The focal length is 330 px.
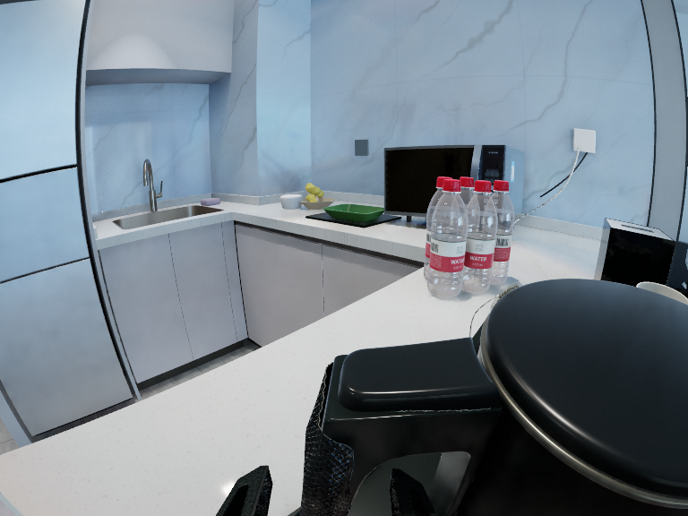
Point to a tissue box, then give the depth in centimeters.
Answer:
(619, 225), 44.7 centimeters

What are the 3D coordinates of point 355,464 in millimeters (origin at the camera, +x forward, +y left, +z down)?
(74, -3, 54)

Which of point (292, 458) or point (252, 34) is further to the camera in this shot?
point (252, 34)

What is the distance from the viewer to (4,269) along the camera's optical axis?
73.9 cm

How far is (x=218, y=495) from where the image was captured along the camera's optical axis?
19.5 cm

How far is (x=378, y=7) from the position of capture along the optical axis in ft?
4.323

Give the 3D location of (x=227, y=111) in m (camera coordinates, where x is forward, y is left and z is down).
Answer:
(1.717, 0.682, -0.861)

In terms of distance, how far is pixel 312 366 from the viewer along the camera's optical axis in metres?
0.372

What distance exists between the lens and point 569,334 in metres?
0.079

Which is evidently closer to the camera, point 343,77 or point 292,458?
point 292,458

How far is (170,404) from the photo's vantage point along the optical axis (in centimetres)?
29.1

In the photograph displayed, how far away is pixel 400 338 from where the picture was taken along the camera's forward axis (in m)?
0.431

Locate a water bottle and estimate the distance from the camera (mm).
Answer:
(451, 267), 525 mm

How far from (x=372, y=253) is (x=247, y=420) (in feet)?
2.583

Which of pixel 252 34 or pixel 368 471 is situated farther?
pixel 252 34

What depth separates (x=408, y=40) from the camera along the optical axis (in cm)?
128.1

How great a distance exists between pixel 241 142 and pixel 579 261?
1.664 m

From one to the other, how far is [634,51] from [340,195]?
1.578 m

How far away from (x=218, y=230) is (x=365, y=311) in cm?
117.5
